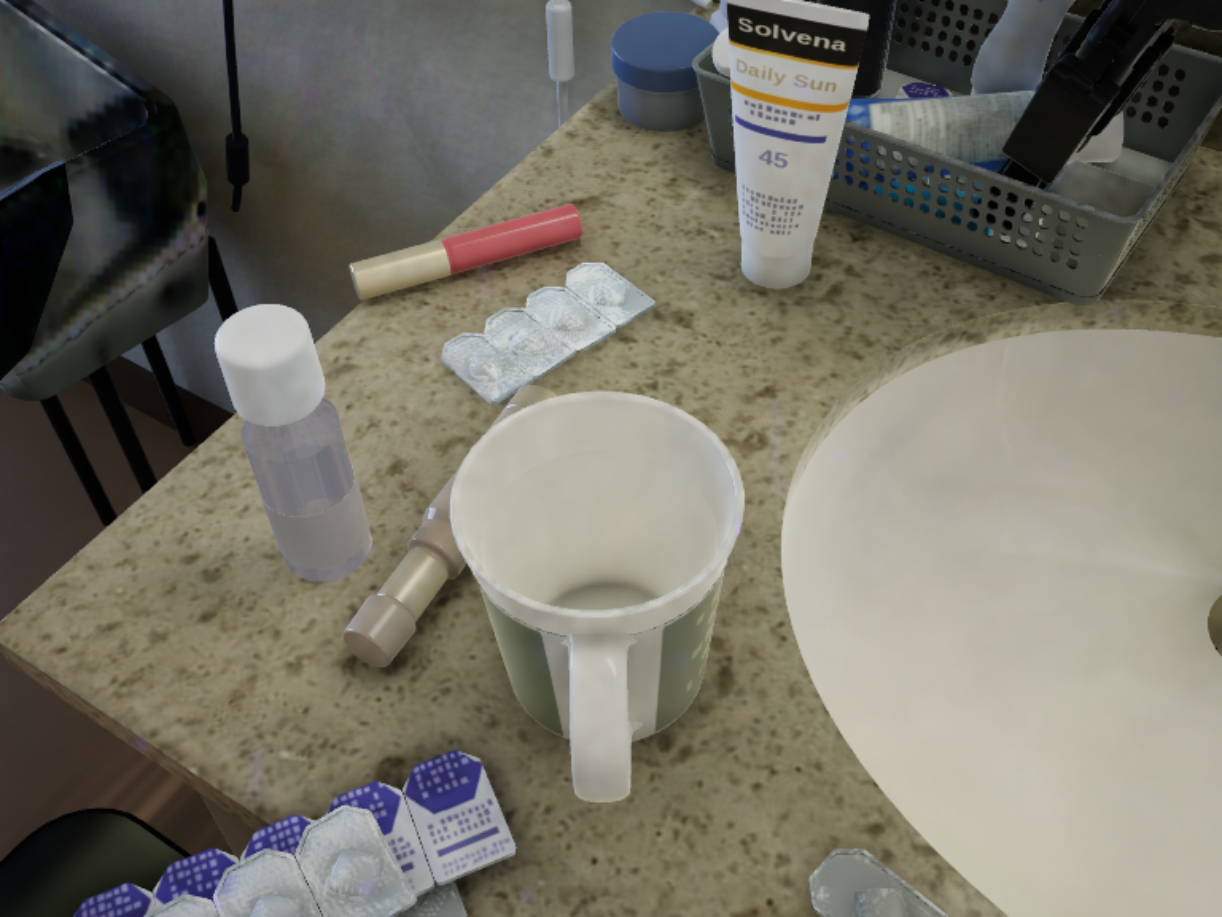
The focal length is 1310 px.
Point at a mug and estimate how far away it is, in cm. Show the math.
Position in the image: (657, 507)
Edges: (555, 398), (679, 717)
Size in the image = sqrt((679 - 555)^2 + (717 - 398)^2) = 342 px
Physical size ≈ 11.9 cm
Depth = focal length * physical size / size in the image = 1310 * 11.9 / 342 = 45.6 cm
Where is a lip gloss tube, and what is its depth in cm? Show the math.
Position in the image: (481, 247)
Edges: (447, 256), (580, 219)
Size in the image = sqrt((580 - 447)^2 + (256 - 219)^2) = 138 px
Physical size ≈ 6.9 cm
Depth = focal length * physical size / size in the image = 1310 * 6.9 / 138 = 65.5 cm
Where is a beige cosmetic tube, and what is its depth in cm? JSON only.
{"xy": [433, 540], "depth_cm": 50.1}
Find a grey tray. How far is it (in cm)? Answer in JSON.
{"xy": [1071, 261], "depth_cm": 63.2}
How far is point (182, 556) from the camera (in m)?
0.532
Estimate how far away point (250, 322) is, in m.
0.447
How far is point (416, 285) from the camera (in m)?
0.640
